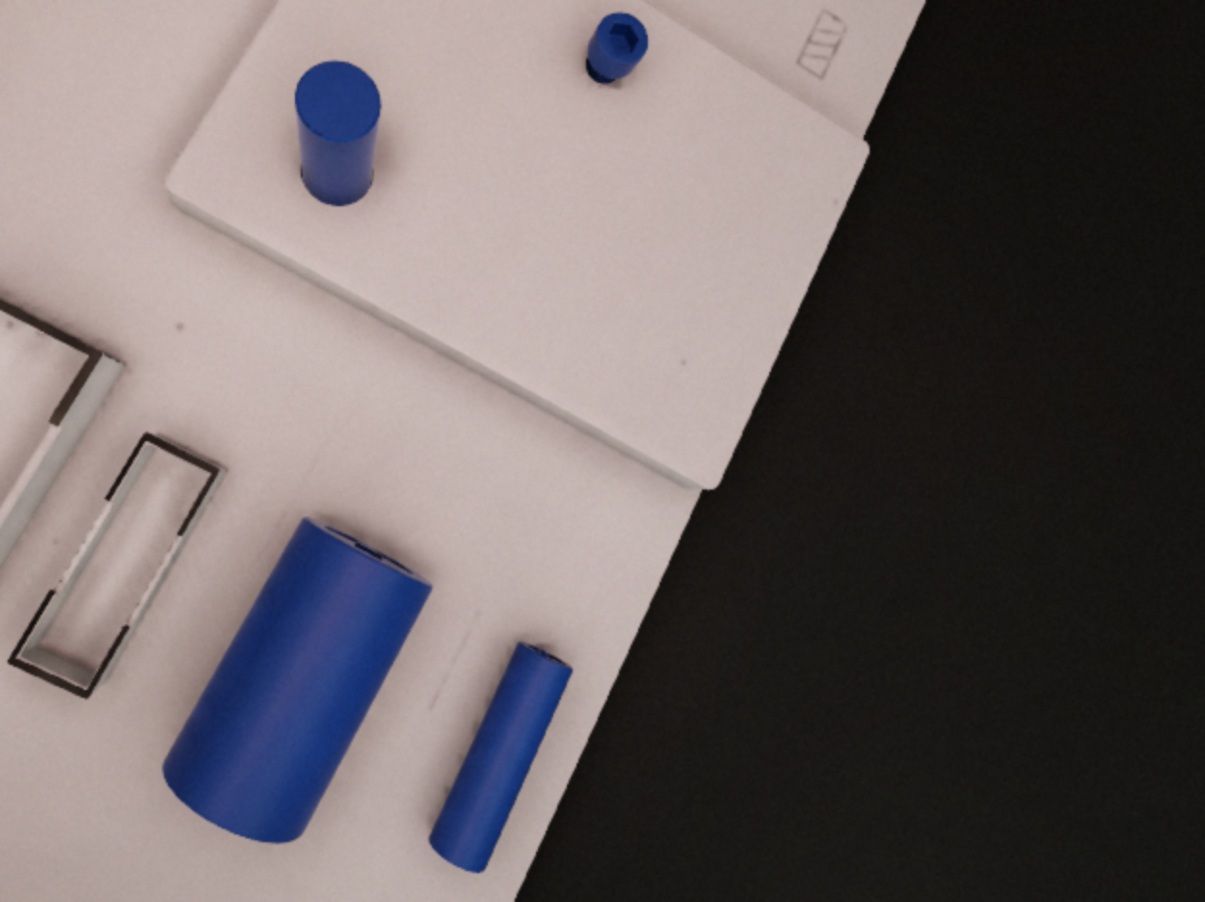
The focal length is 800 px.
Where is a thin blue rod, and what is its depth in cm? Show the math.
Location: (473, 831)
Opposite edges: (452, 863), (546, 651)
Apparent size = √((546 - 452)² + (863 - 651)²) = 232 px
Physical size ≈ 5.0 cm
Distance = focal length × physical size / apparent size = 800 × 5.0 / 232 = 17.2 cm
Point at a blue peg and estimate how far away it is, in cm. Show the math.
Location: (328, 87)
Opposite edges: (298, 132), (377, 132)
Apparent size = 377 - 298 = 79 px
Physical size ≈ 1.5 cm
Distance = focal length × physical size / apparent size = 800 × 1.5 / 79 = 15.2 cm
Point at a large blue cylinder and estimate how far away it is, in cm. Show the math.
Location: (317, 615)
Opposite edges: (225, 649), (362, 721)
Apparent size = √((362 - 225)² + (721 - 649)²) = 155 px
Physical size ≈ 3.2 cm
Distance = focal length × physical size / apparent size = 800 × 3.2 / 155 = 16.5 cm
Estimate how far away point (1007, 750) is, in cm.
23.0
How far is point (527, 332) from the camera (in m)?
0.193
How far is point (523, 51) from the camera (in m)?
0.199
